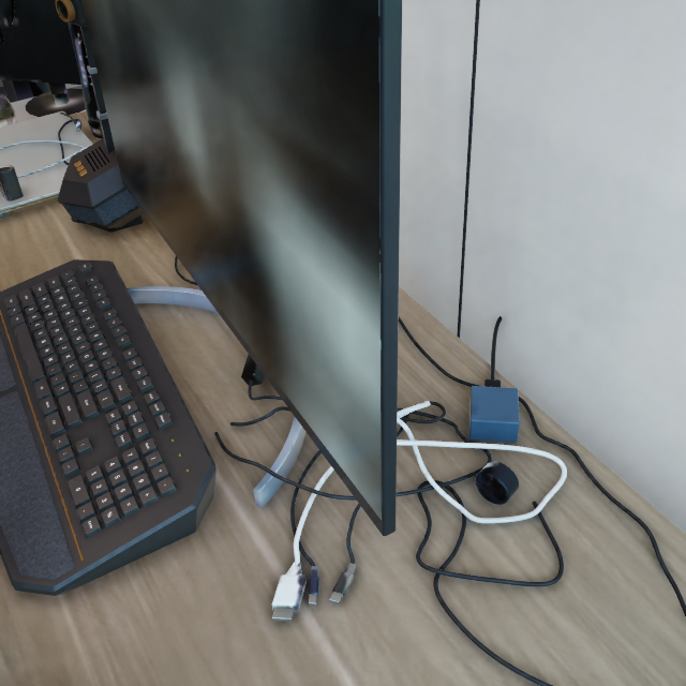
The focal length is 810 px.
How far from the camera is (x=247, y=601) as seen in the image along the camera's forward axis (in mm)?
715

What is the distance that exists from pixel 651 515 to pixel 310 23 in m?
0.556

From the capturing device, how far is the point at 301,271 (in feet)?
2.002

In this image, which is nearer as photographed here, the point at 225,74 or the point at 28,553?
the point at 225,74

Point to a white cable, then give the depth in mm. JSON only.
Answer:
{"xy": [543, 502], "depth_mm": 771}

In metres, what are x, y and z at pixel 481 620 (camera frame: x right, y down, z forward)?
(0.118, 0.237, 0.690)

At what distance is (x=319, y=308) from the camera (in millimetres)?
601

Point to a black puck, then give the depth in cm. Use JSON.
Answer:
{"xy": [495, 481], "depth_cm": 76.5}

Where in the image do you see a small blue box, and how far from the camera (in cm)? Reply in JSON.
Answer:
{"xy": [504, 417], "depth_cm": 83.4}

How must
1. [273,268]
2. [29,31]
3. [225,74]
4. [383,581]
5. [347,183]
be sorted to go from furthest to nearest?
[29,31], [383,581], [273,268], [225,74], [347,183]

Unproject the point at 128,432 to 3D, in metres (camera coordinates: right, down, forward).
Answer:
(-0.217, 0.090, 0.816)

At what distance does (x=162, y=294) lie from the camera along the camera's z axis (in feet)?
3.466

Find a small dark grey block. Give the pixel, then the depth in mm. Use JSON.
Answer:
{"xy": [9, 189], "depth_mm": 1253}

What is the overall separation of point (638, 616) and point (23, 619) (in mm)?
533

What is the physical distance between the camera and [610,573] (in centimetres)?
72.0

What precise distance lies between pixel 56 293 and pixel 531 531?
2.092 ft

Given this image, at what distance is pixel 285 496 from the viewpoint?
0.805 m

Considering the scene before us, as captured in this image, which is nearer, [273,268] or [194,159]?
[273,268]

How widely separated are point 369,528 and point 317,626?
0.366ft

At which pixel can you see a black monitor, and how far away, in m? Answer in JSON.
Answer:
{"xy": [188, 86], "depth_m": 0.711}

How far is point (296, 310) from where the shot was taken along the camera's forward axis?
651mm

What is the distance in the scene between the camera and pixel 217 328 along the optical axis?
1.021 metres

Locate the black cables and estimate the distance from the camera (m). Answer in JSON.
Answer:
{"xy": [515, 582], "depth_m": 0.708}
